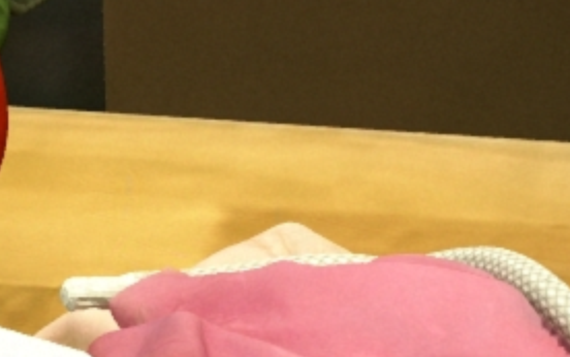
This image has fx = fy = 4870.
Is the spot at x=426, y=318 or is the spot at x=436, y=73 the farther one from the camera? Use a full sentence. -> Checking the spot at x=426, y=318 against the spot at x=436, y=73, the farther from the camera turns out to be the spot at x=436, y=73.
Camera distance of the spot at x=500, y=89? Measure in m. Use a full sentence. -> The estimated depth of the spot at x=500, y=89 from the camera is 2.29 m.
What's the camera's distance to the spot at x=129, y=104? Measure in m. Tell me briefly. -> The depth of the spot at x=129, y=104 is 2.33 m.
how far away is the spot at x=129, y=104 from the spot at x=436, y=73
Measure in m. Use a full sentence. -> Measured point to point, the spot at x=436, y=73 and the spot at x=129, y=104 are 0.15 m apart.
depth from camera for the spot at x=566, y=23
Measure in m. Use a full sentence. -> The spot at x=566, y=23 has a depth from the camera of 2.27 m.
